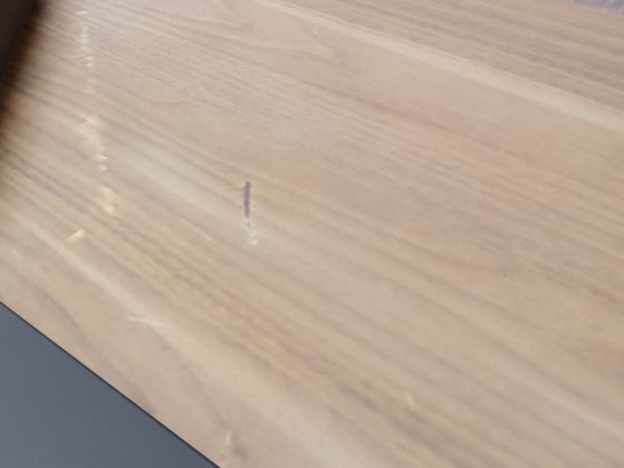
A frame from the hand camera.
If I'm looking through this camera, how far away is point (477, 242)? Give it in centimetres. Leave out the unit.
33.3
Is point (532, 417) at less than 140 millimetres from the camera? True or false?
False.
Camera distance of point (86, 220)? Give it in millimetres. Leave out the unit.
374
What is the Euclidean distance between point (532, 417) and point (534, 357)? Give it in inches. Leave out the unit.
0.9
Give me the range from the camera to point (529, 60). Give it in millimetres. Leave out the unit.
417
